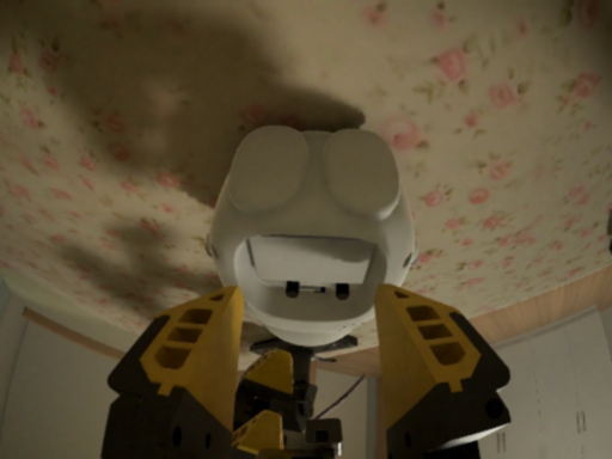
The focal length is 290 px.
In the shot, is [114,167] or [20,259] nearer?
[114,167]

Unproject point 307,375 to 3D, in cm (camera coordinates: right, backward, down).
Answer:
(0.3, -44.8, 24.9)

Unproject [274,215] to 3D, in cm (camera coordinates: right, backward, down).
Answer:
(-1.3, -12.0, -0.6)

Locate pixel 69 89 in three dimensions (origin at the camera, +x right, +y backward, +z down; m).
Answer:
(-0.155, -0.129, -0.092)

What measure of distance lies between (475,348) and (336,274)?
8.1cm

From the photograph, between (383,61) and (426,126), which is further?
(426,126)

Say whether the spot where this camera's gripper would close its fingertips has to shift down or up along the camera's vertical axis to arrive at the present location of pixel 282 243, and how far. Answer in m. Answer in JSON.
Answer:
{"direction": "up", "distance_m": 0.023}

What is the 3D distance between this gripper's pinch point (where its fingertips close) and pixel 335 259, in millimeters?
21

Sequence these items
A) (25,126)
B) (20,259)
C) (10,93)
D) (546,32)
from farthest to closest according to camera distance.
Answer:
(20,259), (25,126), (10,93), (546,32)

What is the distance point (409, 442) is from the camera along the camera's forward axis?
0.254 feet

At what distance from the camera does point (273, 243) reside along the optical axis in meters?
0.13

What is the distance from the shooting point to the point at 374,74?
0.433 feet

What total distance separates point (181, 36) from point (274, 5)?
0.05 metres

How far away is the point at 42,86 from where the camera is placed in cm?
12.2

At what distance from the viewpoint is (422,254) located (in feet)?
0.87

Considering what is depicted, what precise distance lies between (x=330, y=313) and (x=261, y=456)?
9.3cm

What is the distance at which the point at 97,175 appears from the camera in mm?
193

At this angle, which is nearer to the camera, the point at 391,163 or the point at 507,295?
the point at 391,163

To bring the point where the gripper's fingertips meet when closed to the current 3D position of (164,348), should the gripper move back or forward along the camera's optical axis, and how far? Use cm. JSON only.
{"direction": "back", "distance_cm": 4.6}

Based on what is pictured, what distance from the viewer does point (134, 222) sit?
0.24 meters

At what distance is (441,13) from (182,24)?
4.95 inches

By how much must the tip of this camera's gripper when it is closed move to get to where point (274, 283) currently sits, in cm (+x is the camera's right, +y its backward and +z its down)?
(-2.1, -4.2, 0.3)

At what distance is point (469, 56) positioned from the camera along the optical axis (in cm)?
11.4

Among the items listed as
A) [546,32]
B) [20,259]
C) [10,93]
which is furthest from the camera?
[20,259]

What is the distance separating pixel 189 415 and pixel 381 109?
0.536 feet

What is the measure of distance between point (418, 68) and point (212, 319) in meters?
0.15

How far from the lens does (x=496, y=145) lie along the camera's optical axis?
15.6 cm
